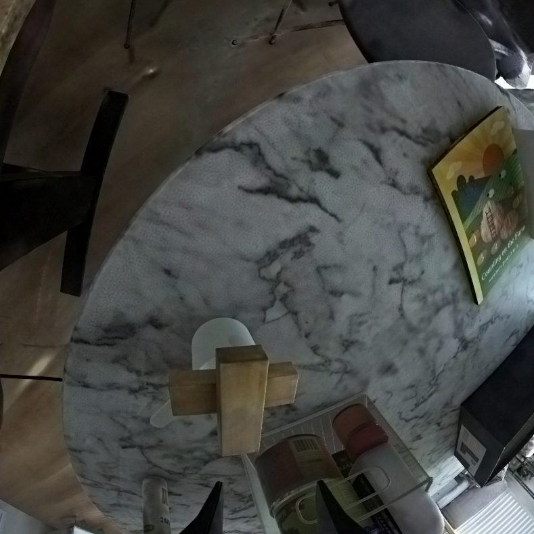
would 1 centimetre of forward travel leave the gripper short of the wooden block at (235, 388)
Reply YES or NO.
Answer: YES
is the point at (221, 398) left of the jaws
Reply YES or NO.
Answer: YES
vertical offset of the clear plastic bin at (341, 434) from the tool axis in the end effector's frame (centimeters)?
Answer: The gripper's vertical error to the clear plastic bin at (341, 434), expressed in its own frame, is 3.7 centimetres down.
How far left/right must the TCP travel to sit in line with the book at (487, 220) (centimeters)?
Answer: Probably 23.6 centimetres to the right.
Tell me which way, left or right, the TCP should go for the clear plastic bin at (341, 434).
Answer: Pretty sure it's right.
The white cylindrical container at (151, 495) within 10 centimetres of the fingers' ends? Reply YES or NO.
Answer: NO
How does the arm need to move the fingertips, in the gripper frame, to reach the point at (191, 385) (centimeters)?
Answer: Head 4.2 centimetres to the left, 4.6 centimetres up and 3.1 centimetres forward.
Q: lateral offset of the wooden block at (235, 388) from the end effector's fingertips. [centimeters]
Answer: About 1.7 centimetres to the left, I think.
